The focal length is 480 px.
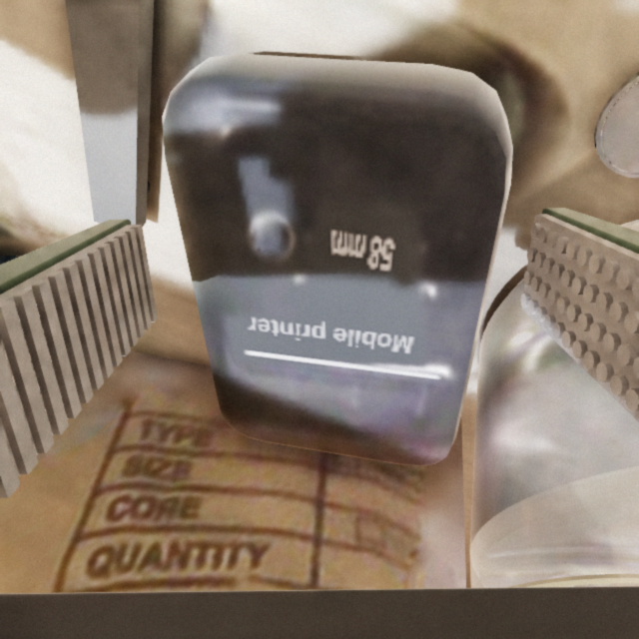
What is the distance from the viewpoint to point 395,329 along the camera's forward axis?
124 mm

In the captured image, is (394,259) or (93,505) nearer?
(394,259)

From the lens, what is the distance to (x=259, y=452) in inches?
7.45

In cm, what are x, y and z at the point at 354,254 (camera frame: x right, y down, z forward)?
(0.8, -1.5, 11.2)

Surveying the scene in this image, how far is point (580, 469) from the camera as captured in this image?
90 mm

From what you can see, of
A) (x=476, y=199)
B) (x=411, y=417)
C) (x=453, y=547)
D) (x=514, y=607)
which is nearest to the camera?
(x=514, y=607)

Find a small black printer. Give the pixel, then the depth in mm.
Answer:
(337,263), 114 mm

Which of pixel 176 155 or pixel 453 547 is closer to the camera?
pixel 176 155

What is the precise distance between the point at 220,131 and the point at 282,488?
0.13 meters

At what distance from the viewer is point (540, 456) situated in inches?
3.92

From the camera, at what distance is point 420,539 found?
0.17m

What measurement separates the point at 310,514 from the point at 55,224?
0.450ft

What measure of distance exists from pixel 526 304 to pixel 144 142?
0.11 m

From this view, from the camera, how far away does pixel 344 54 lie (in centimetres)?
11.4

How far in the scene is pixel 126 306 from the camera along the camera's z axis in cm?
9.4

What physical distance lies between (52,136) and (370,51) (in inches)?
3.83

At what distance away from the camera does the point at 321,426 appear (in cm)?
15.7

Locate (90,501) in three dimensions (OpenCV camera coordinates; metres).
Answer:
(-0.082, 0.065, 0.173)
